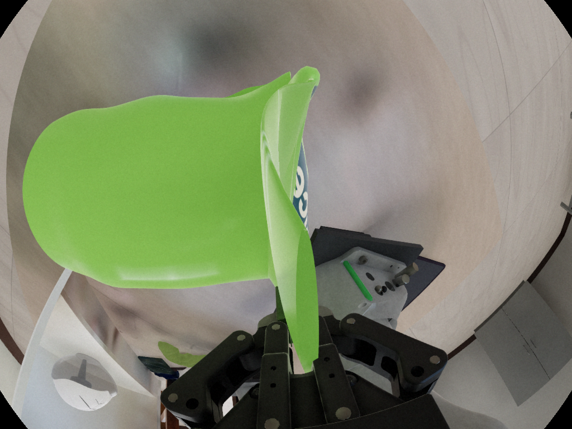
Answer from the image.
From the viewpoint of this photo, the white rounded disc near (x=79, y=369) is 0.330 metres away.
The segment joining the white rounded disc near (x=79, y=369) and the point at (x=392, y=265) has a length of 0.794 metres.
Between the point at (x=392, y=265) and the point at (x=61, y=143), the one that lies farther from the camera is the point at (x=392, y=265).
